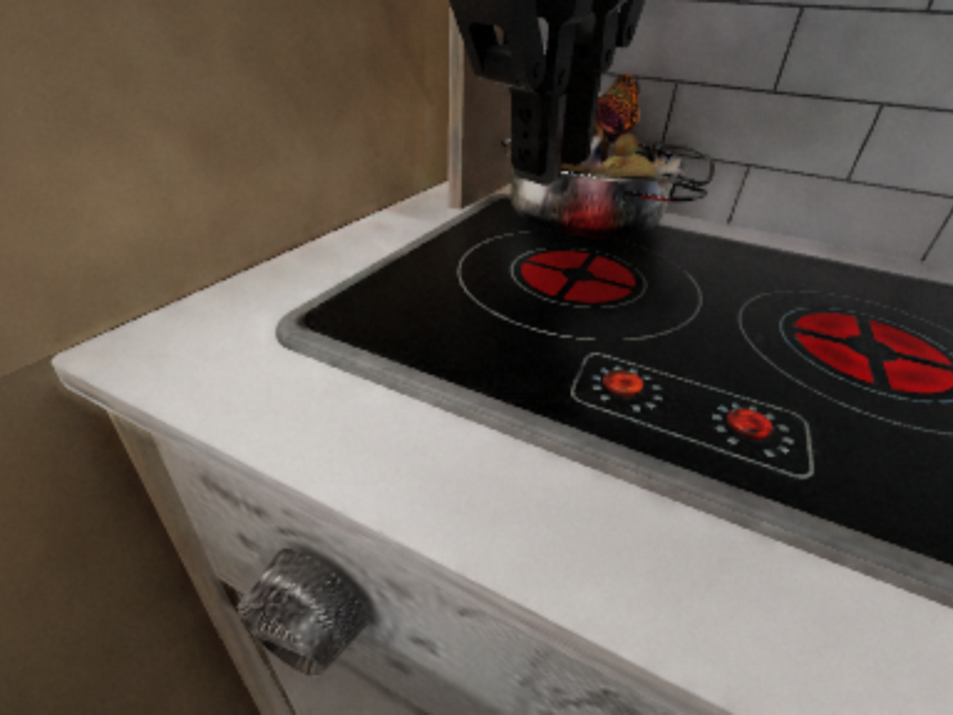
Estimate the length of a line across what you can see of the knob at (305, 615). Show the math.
Physical span ~ 3.5 cm
Edge pixels: (263, 573), (342, 652)
Span in pixels = sqrt((342 - 263)**2 + (652 - 573)**2) = 112 px
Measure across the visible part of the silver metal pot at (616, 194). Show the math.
Physical span ~ 3.2 cm
Edge pixels: (605, 237), (609, 174)
Span in pixels = sqrt((609 - 605)**2 + (237 - 174)**2) = 63 px
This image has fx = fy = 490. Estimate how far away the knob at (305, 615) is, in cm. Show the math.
Distance = focal length * physical span / span in pixels = 490 * 3.5 / 112 = 15.3 cm
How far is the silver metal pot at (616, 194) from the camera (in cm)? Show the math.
Distance = focal length * physical span / span in pixels = 490 * 3.2 / 63 = 24.9 cm
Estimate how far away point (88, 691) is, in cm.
21.4
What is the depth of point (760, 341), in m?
0.18
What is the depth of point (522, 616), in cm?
10.2
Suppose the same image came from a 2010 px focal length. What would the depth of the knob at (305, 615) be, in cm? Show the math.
Distance = focal length * physical span / span in pixels = 2010 * 3.5 / 112 = 62.8 cm
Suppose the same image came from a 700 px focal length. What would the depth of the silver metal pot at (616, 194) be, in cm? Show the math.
Distance = focal length * physical span / span in pixels = 700 * 3.2 / 63 = 35.6 cm
